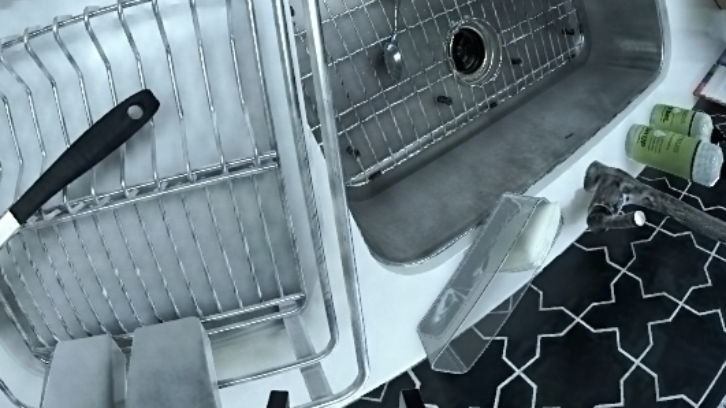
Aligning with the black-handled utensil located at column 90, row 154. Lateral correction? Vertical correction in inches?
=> left: 6 in and up: 4 in
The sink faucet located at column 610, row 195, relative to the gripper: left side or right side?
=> right
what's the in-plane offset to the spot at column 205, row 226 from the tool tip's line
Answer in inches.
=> left: 4 in and up: 2 in
